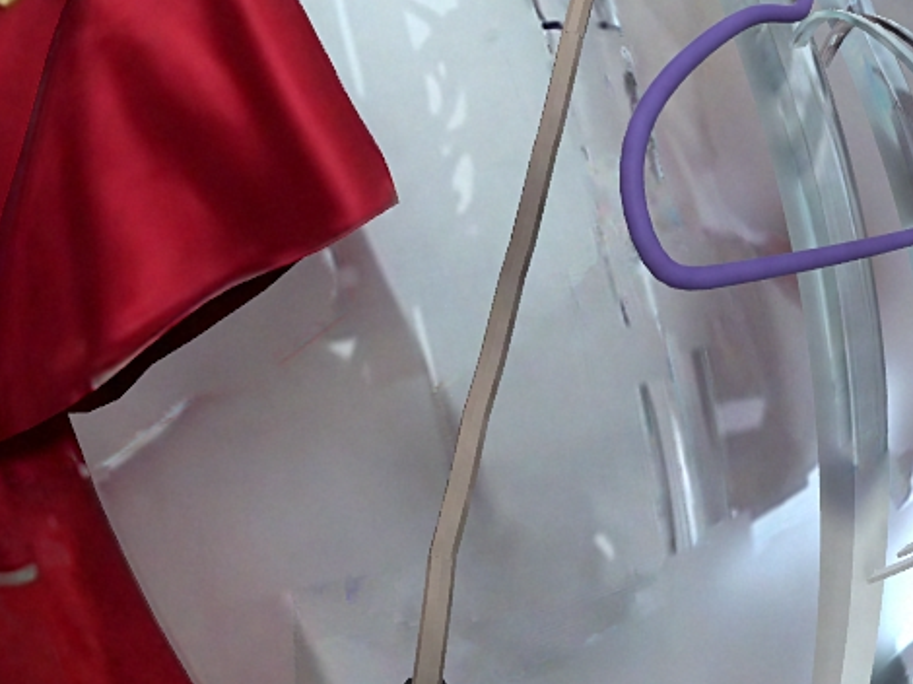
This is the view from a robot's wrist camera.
What's the camera depth reading for the white clothes rack at (840, 663)? Use inches. No need to be exact.
8

In the left-right direction, how far is the white clothes rack at (840, 663) from the fingers? Use inches. No need to be exact.
right by 9

Going by the picture from the wrist, should the gripper shift up or shift down to point at the white clothes rack at (840, 663)?
down

